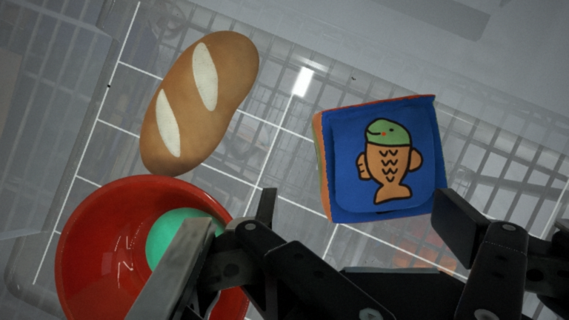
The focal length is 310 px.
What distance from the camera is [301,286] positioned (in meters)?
0.081

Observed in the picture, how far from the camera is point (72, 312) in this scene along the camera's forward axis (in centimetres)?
24.9

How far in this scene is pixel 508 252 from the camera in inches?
3.55

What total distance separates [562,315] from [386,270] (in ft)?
0.217

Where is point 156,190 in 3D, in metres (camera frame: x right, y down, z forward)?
(-0.110, 0.026, 0.264)

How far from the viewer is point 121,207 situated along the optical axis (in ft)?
0.887

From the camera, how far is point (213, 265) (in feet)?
0.360

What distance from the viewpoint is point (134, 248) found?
29.4 cm

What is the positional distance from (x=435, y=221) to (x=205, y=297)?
11.5cm

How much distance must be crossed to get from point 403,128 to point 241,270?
0.131 m

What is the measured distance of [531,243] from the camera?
0.111 m

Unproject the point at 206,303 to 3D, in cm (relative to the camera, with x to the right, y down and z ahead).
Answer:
(-2.8, 5.1, 11.0)

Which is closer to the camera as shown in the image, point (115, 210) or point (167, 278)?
point (167, 278)

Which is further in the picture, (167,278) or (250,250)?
(250,250)

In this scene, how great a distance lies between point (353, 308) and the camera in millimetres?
73

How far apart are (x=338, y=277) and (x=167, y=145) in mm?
197

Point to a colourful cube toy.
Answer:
(381, 164)

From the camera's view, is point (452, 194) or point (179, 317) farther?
point (452, 194)
